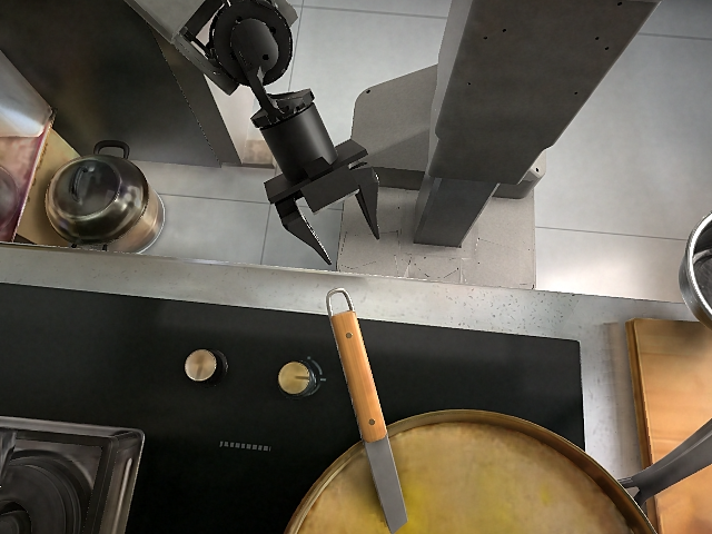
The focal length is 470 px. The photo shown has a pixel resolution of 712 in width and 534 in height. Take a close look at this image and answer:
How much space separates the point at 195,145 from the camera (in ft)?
4.582

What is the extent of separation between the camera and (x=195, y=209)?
147.8 cm

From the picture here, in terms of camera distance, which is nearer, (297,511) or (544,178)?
(297,511)

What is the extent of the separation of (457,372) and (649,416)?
0.223m

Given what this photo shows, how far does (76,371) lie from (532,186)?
1037mm

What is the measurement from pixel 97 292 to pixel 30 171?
0.813 metres

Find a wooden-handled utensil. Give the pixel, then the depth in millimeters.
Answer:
(396, 513), 379 millimeters

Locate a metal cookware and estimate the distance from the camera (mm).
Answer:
(136, 240), 1363 mm

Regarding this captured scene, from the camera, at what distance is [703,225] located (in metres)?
0.525

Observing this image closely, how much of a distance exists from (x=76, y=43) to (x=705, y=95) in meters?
1.931

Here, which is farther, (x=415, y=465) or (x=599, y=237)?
(x=599, y=237)

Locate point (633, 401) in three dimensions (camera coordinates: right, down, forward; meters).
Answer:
(0.334, 0.161, 0.565)

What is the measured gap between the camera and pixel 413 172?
3.791ft

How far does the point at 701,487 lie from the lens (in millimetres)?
520

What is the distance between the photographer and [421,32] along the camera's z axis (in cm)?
170.1

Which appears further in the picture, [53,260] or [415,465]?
[53,260]

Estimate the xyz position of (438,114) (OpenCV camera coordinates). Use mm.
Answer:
(120, -221, 679)

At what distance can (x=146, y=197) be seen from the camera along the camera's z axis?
4.344 ft

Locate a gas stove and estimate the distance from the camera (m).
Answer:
(99, 485), 0.468 m

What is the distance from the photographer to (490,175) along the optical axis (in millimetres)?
809
